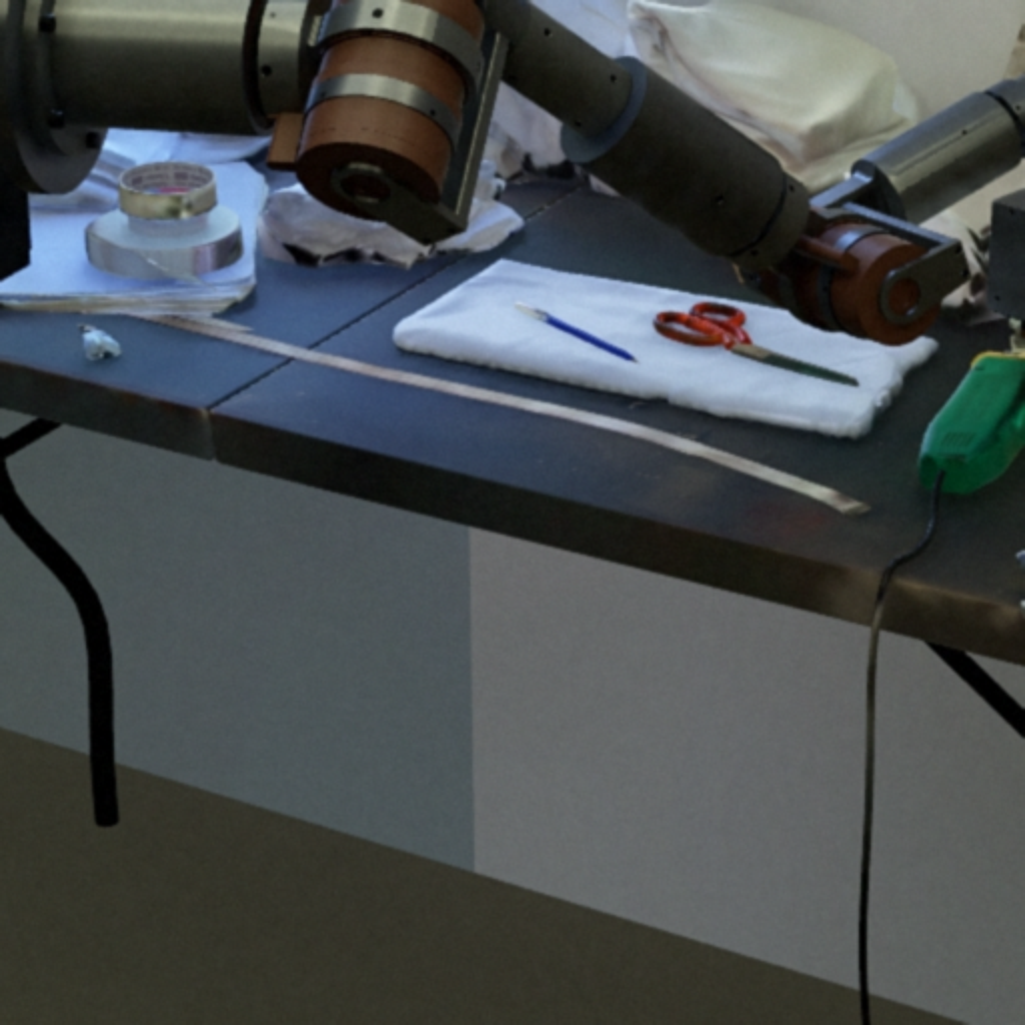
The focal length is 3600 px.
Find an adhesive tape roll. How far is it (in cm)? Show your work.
Pixel: (159, 177)
Edge pixels: (118, 190), (215, 190)
Size in the image = 215 - 118 = 97 px
Physical size ≈ 7.8 cm
Distance = focal length * physical size / size in the image = 3600 * 7.8 / 97 = 289.5 cm
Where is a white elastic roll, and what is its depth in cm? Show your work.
Pixel: (129, 253)
Edge pixels: (86, 252), (244, 246)
Size in the image = sqrt((244 - 86)^2 + (252 - 246)^2) = 158 px
Physical size ≈ 12.8 cm
Distance = focal length * physical size / size in the image = 3600 * 12.8 / 158 = 291.6 cm
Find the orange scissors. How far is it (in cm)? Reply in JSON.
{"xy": [693, 317], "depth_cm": 279.7}
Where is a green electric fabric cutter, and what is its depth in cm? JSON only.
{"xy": [967, 425], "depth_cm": 255.3}
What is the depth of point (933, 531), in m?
2.480
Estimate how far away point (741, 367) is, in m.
2.728
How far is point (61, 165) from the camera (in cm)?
212.1
